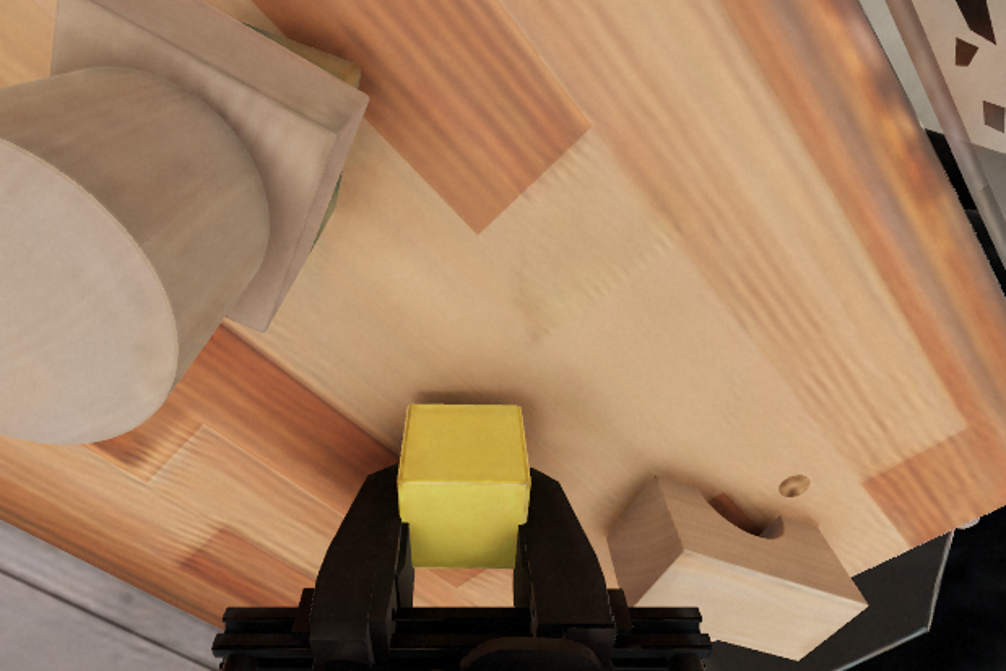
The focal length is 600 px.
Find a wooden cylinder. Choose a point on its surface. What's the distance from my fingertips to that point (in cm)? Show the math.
Where the fingertips would meet: at (463, 498), depth ≈ 15.9 cm
Wooden cylinder: at (112, 242), depth ≈ 4.5 cm
Ahead = object depth - fingertip depth = 4.5 - 15.9 = -11.4 cm
Right of the fingertips ≈ -2.6 cm
Down from the fingertips ≈ -3.3 cm
Distance = sqrt(ahead^2 + right^2 + down^2) = sqrt((-11.4)^2 + (-2.6)^2 + (-3.3)^2) = 12.1 cm
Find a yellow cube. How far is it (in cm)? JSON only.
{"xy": [437, 497], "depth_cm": 13.1}
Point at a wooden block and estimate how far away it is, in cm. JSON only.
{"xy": [668, 554], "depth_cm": 15.7}
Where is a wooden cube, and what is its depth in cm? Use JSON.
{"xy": [306, 158], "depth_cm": 6.9}
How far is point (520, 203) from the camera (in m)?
0.130
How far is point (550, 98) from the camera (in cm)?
11.8
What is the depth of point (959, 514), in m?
0.186
